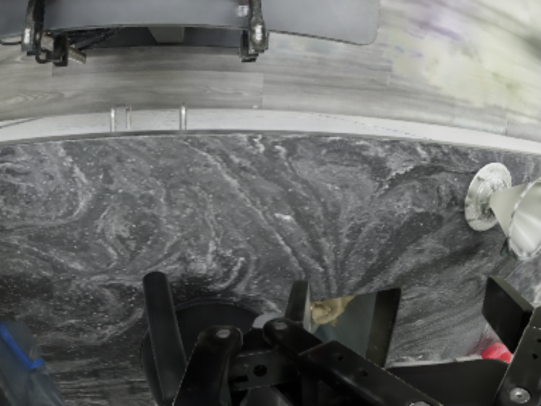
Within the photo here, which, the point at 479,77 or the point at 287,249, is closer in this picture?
the point at 287,249

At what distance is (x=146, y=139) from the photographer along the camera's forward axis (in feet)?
0.899

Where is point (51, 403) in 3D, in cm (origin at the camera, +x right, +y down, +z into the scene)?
(-43.1, 36.3, 48.1)

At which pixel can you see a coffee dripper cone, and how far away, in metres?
(528, 208), 0.346 metres

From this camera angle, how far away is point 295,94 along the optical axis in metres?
1.147

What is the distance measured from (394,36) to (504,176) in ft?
3.279

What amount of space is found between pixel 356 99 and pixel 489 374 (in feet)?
4.056

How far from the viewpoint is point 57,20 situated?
1.037 ft

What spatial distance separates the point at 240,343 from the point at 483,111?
5.506 feet

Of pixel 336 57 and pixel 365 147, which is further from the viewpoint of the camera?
pixel 336 57

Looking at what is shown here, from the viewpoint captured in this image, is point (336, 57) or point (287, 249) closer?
point (287, 249)

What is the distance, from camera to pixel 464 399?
0.218ft

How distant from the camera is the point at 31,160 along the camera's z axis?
25.2 cm

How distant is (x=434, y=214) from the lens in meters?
0.371

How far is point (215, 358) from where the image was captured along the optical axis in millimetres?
93

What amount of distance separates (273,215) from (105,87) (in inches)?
37.18

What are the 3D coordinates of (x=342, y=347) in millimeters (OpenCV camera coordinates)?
(19, 40, 88)

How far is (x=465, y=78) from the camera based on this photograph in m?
1.280
